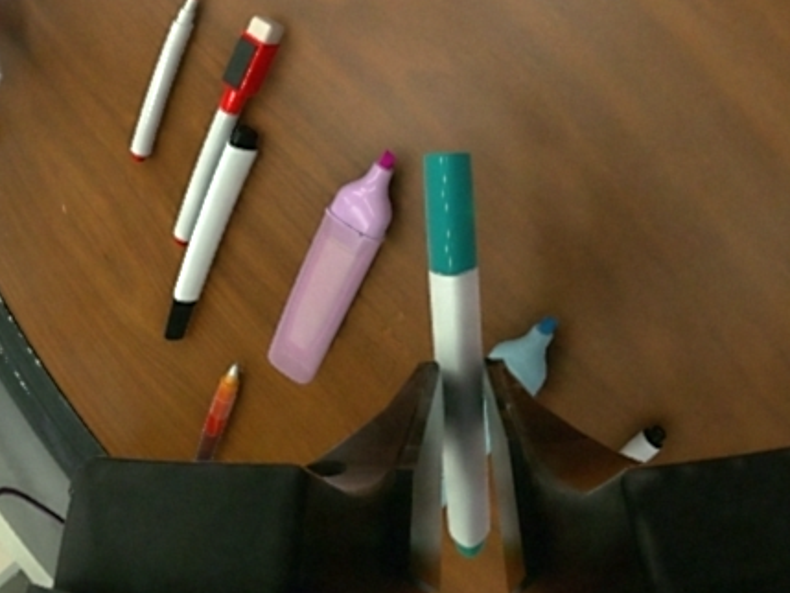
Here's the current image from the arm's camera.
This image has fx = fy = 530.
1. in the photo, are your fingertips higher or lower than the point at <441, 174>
The fingertips are lower in the photo.
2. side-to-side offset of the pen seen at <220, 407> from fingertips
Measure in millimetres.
From here, 124 mm to the left.
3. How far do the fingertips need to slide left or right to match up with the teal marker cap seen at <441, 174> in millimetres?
I'd say 3 mm to the left.
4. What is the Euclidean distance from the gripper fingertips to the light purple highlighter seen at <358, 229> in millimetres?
69 mm away.
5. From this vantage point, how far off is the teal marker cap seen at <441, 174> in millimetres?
Its depth is about 123 mm.
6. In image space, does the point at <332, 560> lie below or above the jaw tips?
In the image, the point at <332, 560> is below the jaw tips.
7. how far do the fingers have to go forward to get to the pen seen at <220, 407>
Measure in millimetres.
45 mm along the approach axis.
